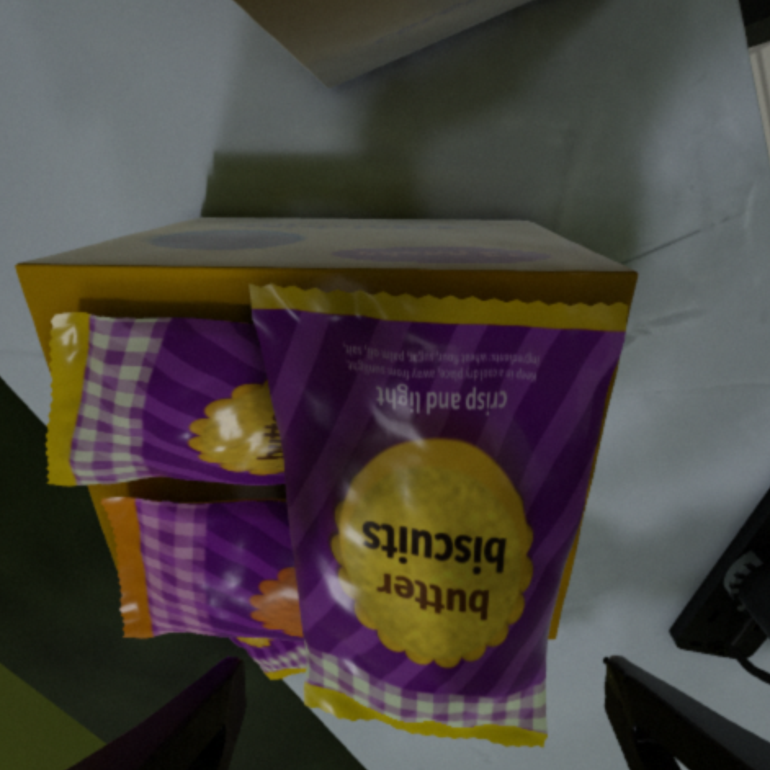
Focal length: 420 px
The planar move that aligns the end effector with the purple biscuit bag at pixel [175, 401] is 7.2 centimetres left and 6.7 centimetres up.
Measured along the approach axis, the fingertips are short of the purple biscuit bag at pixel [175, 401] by 1.7 centimetres.
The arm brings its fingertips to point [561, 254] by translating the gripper 5.3 centimetres right, 11.5 centimetres up and 4.6 centimetres forward.
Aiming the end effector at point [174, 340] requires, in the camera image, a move up.
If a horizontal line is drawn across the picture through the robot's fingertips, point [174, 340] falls above it.
